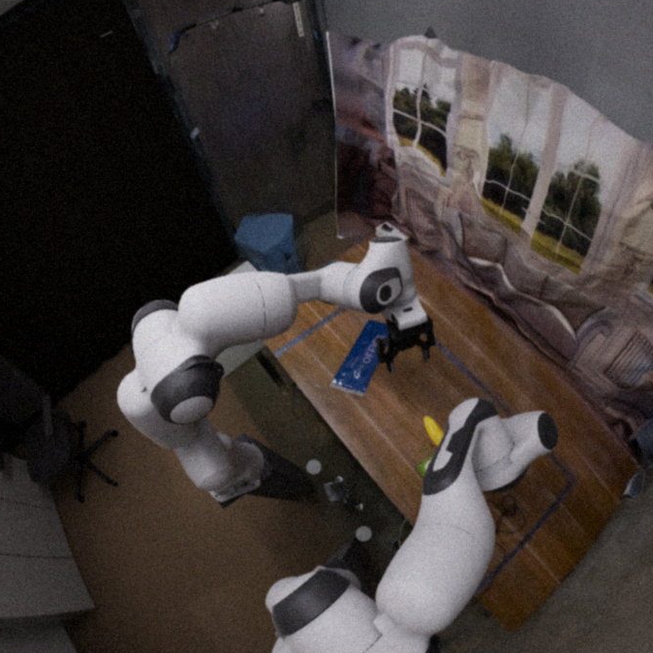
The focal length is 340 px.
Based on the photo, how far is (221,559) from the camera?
1557 millimetres

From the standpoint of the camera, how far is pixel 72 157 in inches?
51.42

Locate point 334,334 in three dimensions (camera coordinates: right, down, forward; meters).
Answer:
(0.030, 0.030, 1.224)

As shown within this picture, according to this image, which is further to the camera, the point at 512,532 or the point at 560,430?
the point at 560,430

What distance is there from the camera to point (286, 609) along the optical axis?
0.263 m

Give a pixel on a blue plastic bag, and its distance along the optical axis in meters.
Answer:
(363, 356), 1.158 meters

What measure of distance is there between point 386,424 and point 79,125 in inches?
79.32

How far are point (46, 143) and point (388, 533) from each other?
108.59 inches

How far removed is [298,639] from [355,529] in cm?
155.9

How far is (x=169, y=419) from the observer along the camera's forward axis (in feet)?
1.407

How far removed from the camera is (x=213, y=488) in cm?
65.4

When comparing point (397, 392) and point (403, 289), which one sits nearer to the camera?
point (403, 289)

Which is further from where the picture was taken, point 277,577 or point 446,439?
point 277,577

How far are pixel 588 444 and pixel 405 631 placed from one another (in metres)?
1.041

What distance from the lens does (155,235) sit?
199.0 centimetres

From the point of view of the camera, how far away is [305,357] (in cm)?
119.3

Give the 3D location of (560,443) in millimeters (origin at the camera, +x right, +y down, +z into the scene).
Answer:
(784, 383, 898)

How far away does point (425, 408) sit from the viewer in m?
1.040
